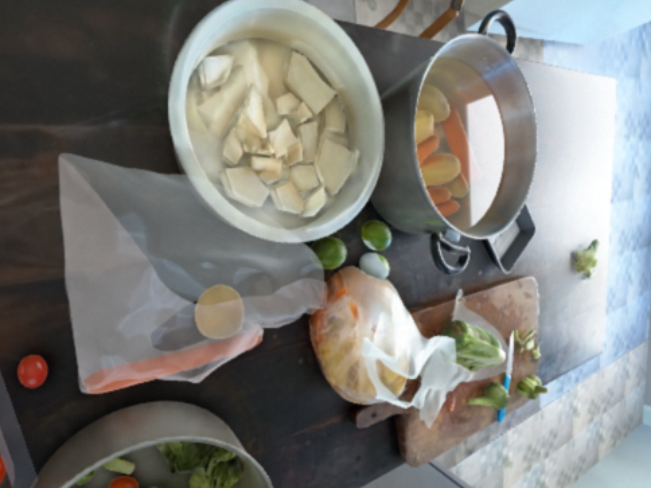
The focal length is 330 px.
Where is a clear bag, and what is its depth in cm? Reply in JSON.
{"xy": [154, 258], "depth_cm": 35.0}
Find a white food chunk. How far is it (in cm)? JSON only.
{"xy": [213, 73], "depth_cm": 31.4}
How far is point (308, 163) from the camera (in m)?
0.386
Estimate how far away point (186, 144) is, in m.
0.282
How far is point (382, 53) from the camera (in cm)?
47.7
